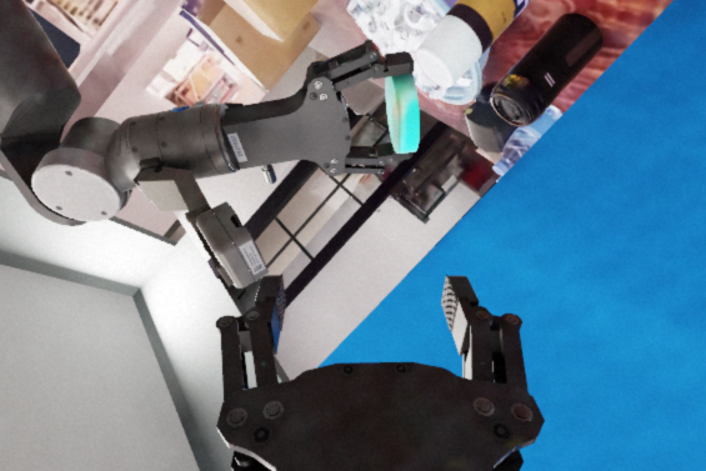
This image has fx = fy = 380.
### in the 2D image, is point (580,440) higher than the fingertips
no

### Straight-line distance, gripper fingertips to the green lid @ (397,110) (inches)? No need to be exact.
6 inches

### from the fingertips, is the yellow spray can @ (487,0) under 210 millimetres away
no

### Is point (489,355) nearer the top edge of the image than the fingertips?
no

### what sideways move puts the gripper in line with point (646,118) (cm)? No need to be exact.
29 centimetres right

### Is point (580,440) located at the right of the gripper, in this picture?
yes

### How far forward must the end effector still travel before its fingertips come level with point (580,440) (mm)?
35 millimetres

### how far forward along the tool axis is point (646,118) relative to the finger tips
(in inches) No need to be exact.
10 inches

